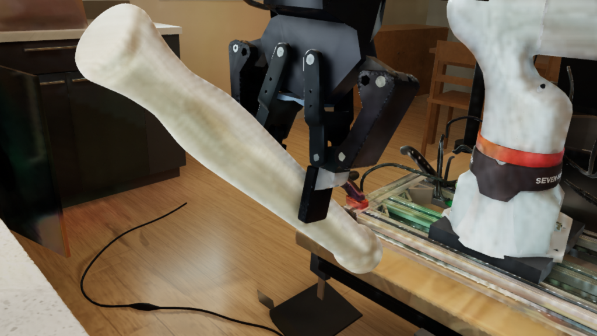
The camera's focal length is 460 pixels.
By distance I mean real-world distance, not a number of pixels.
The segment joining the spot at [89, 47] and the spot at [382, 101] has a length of 139 mm.
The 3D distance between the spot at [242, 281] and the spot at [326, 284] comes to 349 mm.
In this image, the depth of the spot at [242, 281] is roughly 1920 mm.
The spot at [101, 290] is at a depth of 1831 mm.
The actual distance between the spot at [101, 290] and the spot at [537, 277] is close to 1669 mm.
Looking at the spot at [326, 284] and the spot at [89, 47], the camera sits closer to the spot at [89, 47].
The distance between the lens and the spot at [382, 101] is 239 mm.
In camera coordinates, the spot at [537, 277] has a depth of 632 mm.
